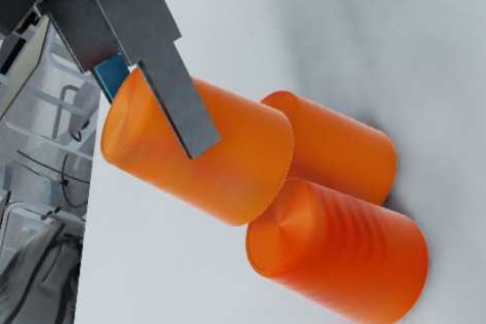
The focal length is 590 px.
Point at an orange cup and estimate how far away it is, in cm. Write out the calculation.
Pixel: (360, 273)
Edges: (312, 302), (363, 200)
Size in the image = √((363 - 312)² + (302 - 200)²) = 114 px
Real size ≈ 6.0 cm
Distance = focal length · real size / size in the image = 590 · 6.0 / 114 = 31.1 cm
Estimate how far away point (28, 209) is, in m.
1.545
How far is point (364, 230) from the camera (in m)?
0.297
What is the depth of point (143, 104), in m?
0.271
